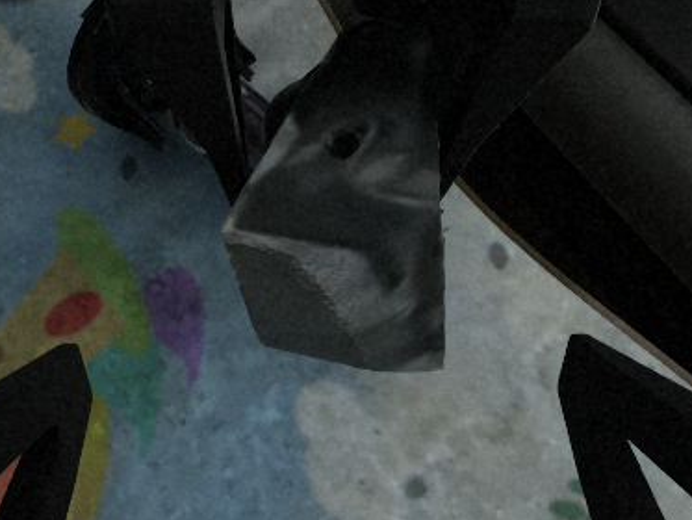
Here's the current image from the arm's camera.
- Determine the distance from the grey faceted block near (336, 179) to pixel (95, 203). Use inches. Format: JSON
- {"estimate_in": 7.0}
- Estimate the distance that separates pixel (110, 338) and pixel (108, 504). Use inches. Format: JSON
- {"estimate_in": 2.5}
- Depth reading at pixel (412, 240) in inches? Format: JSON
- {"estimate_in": 5.7}
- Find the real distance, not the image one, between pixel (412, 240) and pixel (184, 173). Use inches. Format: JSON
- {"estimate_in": 6.8}
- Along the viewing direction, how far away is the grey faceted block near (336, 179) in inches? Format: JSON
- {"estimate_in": 5.7}
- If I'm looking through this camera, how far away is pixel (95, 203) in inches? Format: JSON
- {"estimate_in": 11.2}
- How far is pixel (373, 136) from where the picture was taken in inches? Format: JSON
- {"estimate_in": 5.9}
